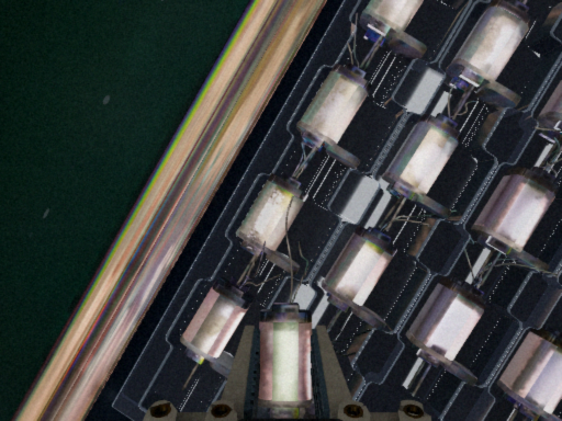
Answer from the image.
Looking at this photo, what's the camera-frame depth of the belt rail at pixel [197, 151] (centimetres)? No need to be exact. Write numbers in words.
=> twenty-five centimetres
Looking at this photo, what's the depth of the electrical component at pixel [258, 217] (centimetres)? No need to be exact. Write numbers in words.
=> twenty-three centimetres
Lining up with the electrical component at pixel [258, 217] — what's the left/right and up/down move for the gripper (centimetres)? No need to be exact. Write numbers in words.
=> left: one centimetre, up: five centimetres
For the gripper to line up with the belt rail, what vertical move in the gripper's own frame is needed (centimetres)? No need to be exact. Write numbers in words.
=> up: eight centimetres
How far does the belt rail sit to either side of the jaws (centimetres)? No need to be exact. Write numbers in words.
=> left: six centimetres
